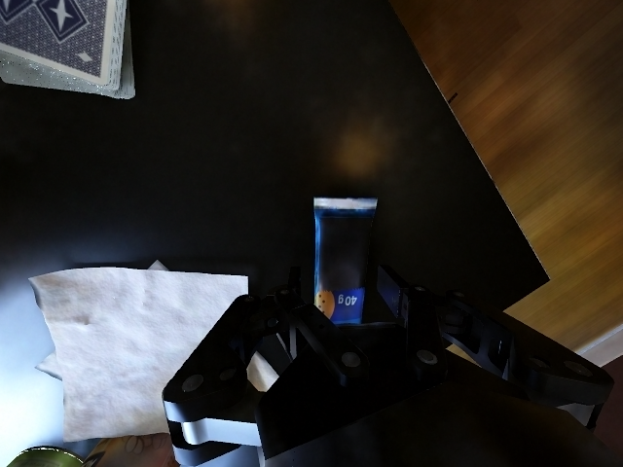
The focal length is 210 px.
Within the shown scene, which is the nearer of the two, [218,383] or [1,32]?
[218,383]

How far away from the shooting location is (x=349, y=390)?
6.4cm

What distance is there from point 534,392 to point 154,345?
0.25m

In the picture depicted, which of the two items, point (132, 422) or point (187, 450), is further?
point (132, 422)

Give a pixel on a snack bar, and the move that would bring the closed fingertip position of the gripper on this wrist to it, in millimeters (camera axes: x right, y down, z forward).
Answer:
(348,284), offset (8, 9, 2)

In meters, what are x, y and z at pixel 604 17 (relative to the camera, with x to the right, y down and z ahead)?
(1.090, -0.805, 0.781)

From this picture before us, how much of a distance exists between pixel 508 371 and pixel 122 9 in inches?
10.62

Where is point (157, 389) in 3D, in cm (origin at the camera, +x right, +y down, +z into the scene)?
(-14.4, 14.6, 19.6)

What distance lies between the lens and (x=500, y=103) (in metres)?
0.84

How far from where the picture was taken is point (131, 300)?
0.18m

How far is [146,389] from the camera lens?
19.6cm

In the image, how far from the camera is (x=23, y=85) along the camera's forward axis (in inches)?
5.70

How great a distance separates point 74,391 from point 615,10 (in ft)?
5.75

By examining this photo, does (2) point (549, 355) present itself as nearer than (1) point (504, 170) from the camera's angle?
Yes

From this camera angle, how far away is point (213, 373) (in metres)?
0.07

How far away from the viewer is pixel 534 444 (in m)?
0.03

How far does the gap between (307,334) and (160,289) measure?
0.511 feet

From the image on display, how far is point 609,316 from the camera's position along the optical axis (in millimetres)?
1092
